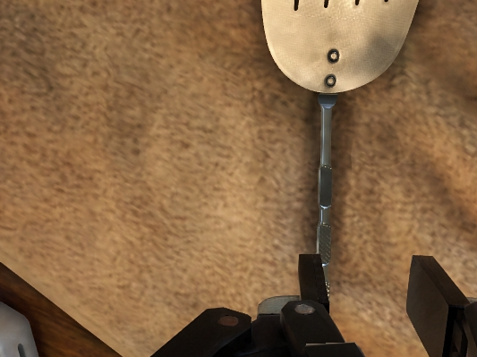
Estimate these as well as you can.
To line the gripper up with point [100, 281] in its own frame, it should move 0.11 m left and 0.03 m down.
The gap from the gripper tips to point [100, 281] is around 0.14 m.
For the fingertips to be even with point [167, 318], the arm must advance 0.07 m.
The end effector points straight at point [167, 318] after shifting 0.08 m left and 0.05 m down.
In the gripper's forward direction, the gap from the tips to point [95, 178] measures 0.08 m.
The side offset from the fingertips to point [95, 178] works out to 0.11 m left.
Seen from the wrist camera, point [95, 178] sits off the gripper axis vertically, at 0.02 m up.
